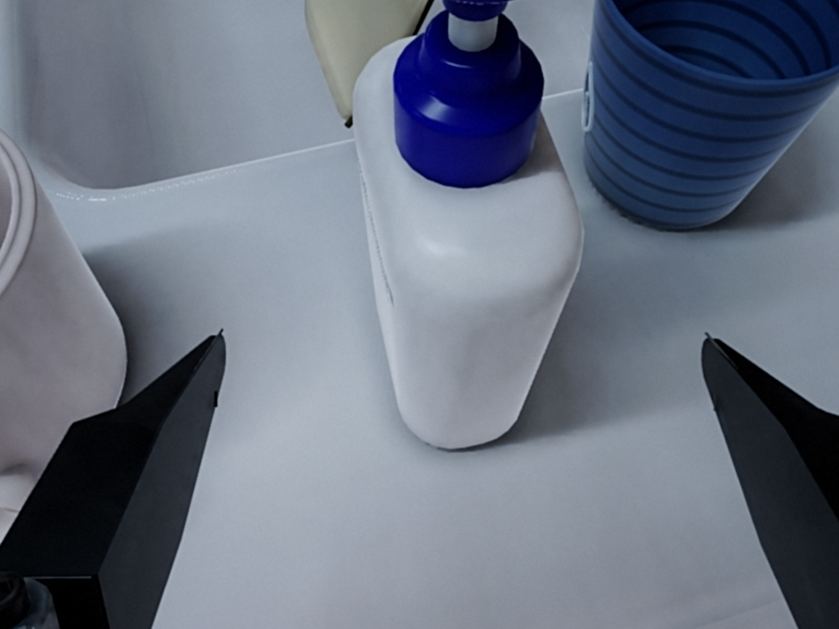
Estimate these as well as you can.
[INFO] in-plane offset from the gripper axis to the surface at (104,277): 4.6 in left, 2.3 in down
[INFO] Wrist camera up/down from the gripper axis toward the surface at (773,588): down
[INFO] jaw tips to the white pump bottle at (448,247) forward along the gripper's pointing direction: 0.8 in
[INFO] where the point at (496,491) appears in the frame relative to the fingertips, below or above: below
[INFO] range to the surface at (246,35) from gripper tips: 17.3 in
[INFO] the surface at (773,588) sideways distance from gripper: 3.6 in right
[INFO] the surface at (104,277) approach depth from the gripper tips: 5.0 in
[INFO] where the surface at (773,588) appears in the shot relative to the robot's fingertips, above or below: below
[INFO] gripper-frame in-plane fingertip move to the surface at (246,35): 4.9 in left, 1.4 in down
